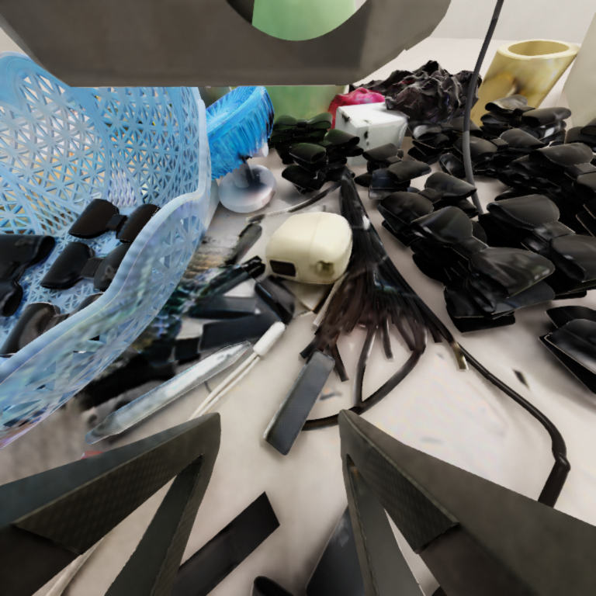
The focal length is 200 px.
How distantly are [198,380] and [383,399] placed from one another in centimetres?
10.2

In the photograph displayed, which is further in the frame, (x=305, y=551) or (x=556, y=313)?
(x=556, y=313)

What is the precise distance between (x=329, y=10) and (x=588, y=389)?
38.3 centimetres

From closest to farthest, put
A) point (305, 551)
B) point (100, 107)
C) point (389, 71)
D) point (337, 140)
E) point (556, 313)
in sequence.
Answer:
point (305, 551) → point (556, 313) → point (100, 107) → point (337, 140) → point (389, 71)

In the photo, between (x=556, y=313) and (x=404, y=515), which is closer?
(x=404, y=515)

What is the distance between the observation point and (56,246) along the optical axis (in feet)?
0.52

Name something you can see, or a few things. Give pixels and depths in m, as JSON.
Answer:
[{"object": "black bow", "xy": [435, 188], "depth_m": 0.152}, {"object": "dark grey bar", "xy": [289, 410], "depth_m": 0.100}, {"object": "light blue lattice basket", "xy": [19, 376], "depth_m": 0.042}]

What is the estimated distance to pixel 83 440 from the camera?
10.8 cm

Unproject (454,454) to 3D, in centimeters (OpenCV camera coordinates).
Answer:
(7.3, 7.3, 9.4)

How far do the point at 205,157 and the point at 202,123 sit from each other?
1.2 cm

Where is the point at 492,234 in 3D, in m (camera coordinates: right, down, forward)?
(0.137, -0.045, 0.142)

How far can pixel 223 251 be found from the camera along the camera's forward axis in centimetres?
17.7

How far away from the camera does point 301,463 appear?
96mm

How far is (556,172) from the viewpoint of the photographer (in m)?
0.16

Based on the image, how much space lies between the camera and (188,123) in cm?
11.7

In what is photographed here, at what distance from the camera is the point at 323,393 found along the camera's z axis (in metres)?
0.11

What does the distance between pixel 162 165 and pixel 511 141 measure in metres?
0.30

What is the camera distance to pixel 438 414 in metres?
0.10
